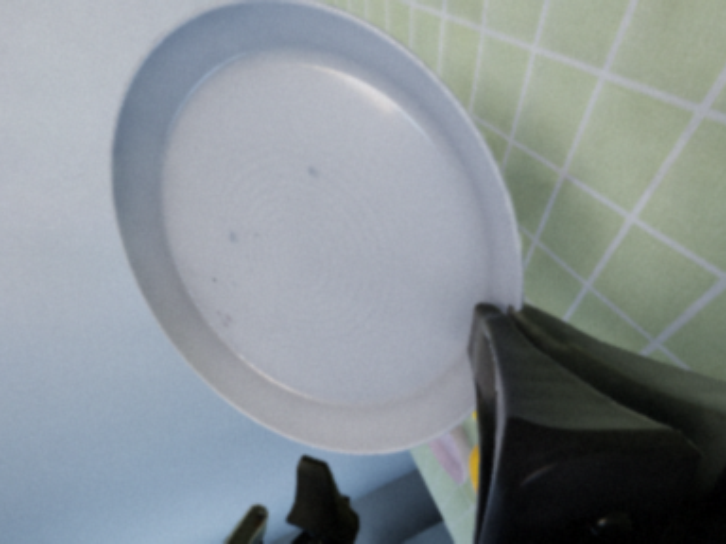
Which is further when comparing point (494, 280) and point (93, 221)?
point (93, 221)

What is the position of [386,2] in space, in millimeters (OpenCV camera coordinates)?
(17, -209, 275)

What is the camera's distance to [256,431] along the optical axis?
1384 millimetres

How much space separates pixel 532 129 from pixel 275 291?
0.526 feet

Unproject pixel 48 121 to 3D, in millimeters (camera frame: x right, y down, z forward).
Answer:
(-389, -185, 409)

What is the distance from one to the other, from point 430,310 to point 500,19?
15.9 cm

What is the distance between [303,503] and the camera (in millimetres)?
259

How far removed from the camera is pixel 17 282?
0.53m

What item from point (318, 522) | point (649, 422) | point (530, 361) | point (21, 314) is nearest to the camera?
point (649, 422)

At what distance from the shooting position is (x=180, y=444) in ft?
3.90

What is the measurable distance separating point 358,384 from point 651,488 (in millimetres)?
134

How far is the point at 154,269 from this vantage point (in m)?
0.18

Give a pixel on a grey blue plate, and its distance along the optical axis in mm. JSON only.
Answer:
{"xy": [392, 210], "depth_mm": 131}

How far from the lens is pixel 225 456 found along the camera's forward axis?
56.65 inches

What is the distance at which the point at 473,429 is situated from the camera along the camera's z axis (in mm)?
445

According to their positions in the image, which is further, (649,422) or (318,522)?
(318,522)

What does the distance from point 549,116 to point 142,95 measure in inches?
7.36

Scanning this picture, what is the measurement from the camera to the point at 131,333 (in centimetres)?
71.8
